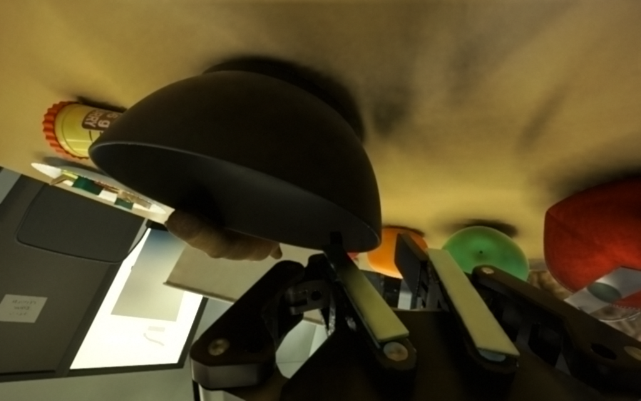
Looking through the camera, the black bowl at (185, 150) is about 9 centimetres away.
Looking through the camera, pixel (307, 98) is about 12 centimetres away.
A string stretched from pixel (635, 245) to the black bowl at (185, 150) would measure 20 centimetres.
